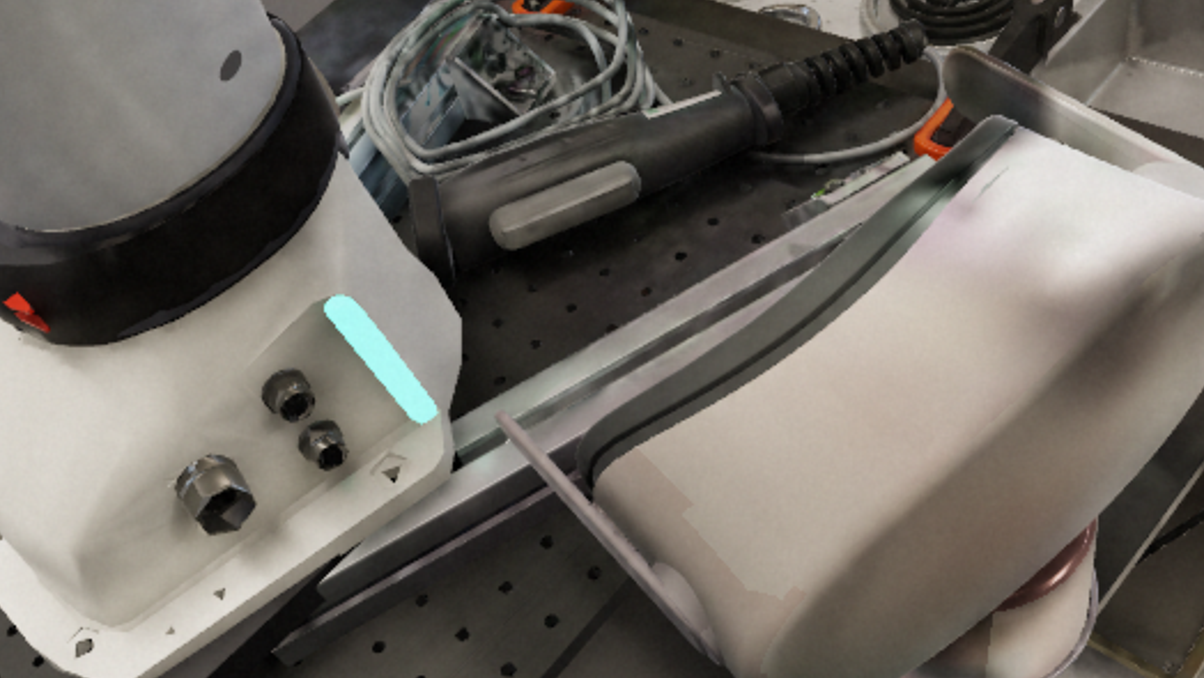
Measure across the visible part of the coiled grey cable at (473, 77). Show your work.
True size: about 14.2 cm
Edges: (363, 117), (631, 21)
Size in pixels = sqrt((631 - 363)^2 + (117 - 21)^2) = 285 px
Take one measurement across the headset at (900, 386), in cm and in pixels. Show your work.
True size: about 19.2 cm
Edges: (645, 590), (1185, 160)
Size in pixels = sqrt((1185 - 645)^2 + (590 - 160)^2) = 690 px
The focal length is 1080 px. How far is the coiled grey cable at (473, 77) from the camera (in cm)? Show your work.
Depth = focal length * true size / size in pixels = 1080 * 14.2 / 285 = 53.8 cm
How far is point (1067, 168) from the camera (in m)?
0.287
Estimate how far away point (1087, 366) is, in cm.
25.7
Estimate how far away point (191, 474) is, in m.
0.371
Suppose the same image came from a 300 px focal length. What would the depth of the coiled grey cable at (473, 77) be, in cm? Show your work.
Depth = focal length * true size / size in pixels = 300 * 14.2 / 285 = 14.9 cm
